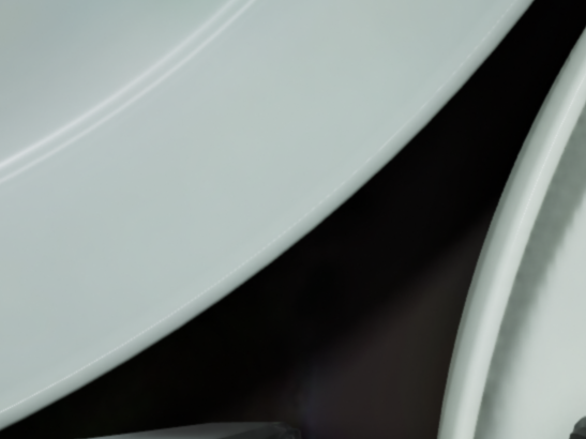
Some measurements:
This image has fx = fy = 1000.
The estimated depth of the surface at (248, 267) from the camera is 65 millimetres.
The z-distance from the camera to the surface at (136, 43) is 79 millimetres.
Measured from the camera, the surface at (389, 134) is 68 millimetres away.
The camera's distance to the surface at (266, 213) comes out to 68 millimetres.
In camera coordinates, the surface at (135, 292) has a depth of 67 millimetres.
